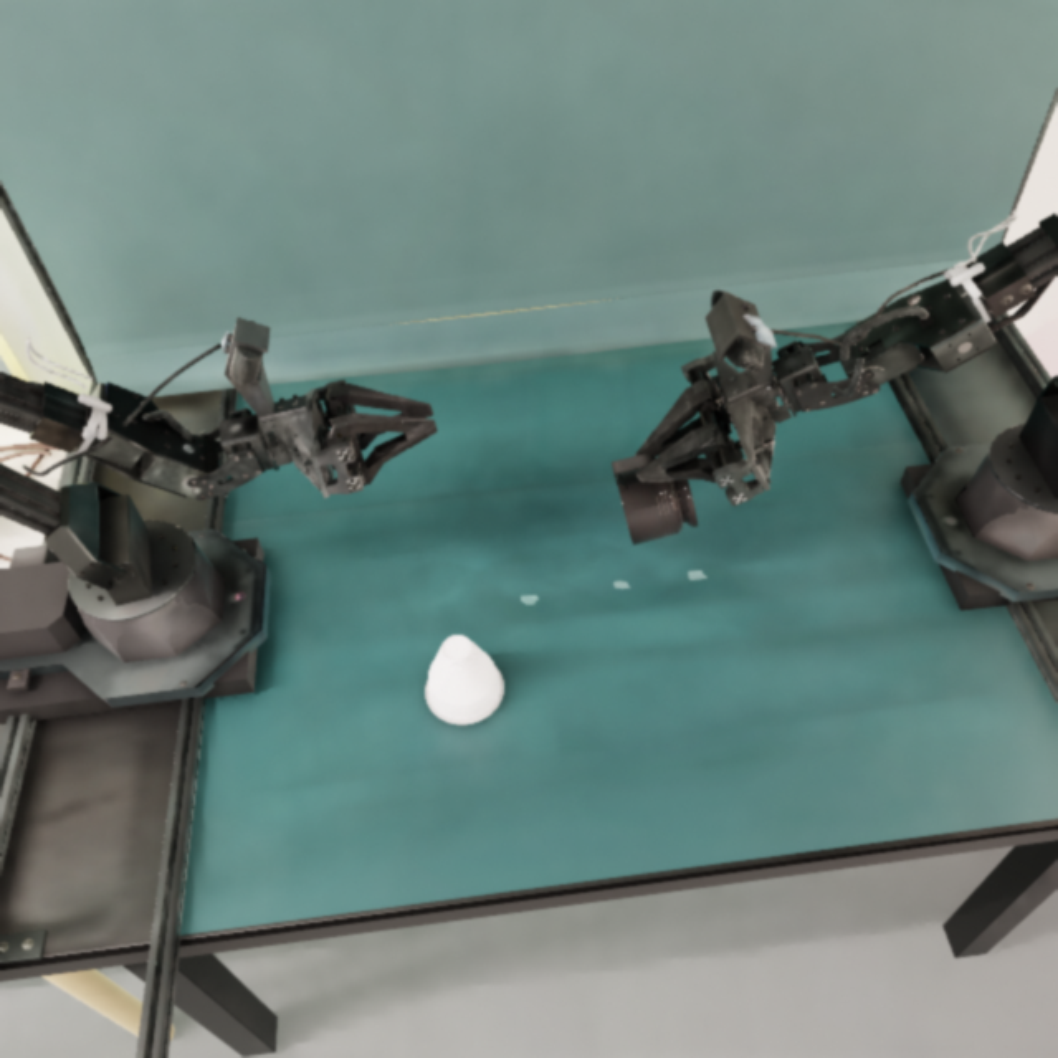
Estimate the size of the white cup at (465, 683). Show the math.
Physical size ≈ 8.3 cm
Edge pixels: (446, 722), (482, 649)
Size in the image = √((482 - 446)² + (722 - 649)²) = 81 px
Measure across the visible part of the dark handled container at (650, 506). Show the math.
Physical size ≈ 6.6 cm
Edge pixels: (622, 504), (689, 486)
Size in the image = √((689 - 622)² + (504 - 486)²) = 69 px
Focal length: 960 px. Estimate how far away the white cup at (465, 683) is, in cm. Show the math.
Distance from the camera = focal length · physical size / size in the image = 960 · 8.3 / 81 = 98.4 cm
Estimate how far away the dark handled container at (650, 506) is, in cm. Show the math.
Distance from the camera = focal length · physical size / size in the image = 960 · 6.6 / 69 = 91.8 cm
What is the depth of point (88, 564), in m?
0.859
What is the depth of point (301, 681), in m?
0.996
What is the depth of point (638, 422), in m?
1.213
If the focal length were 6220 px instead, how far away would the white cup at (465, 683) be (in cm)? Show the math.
Distance from the camera = focal length · physical size / size in the image = 6220 · 8.3 / 81 = 637.4 cm
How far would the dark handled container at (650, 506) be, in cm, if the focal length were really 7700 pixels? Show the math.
Distance from the camera = focal length · physical size / size in the image = 7700 · 6.6 / 69 = 736.5 cm
